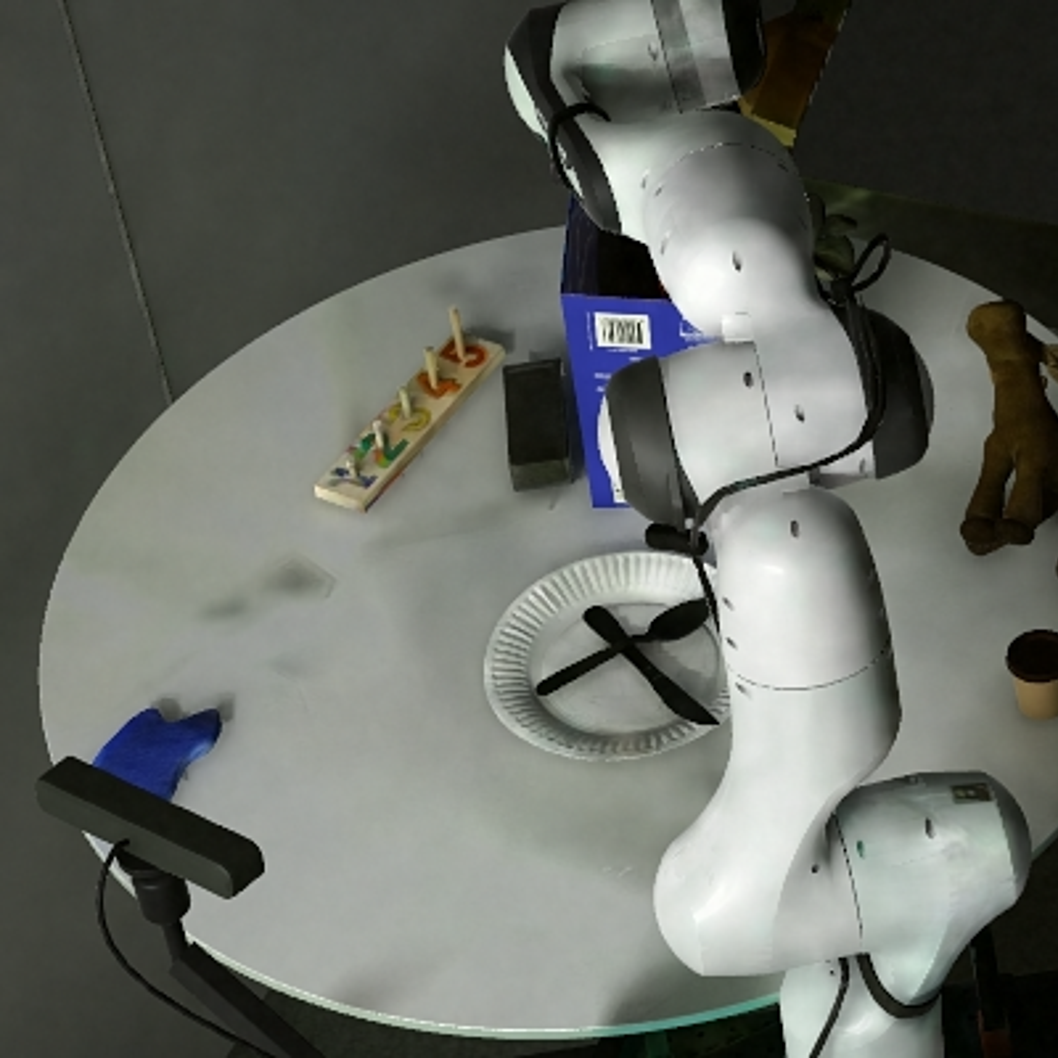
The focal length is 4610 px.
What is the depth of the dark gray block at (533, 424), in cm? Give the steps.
Physical span ≈ 5.2 cm
Opposite edges: (505, 427), (568, 422)
Span in pixels = sqrt((568 - 505)^2 + (427 - 422)^2) = 63 px
Depth = focal length * physical span / span in pixels = 4610 * 5.2 / 63 = 380.5 cm
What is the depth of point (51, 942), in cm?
438.6
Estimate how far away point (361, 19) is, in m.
4.586
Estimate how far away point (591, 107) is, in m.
3.174
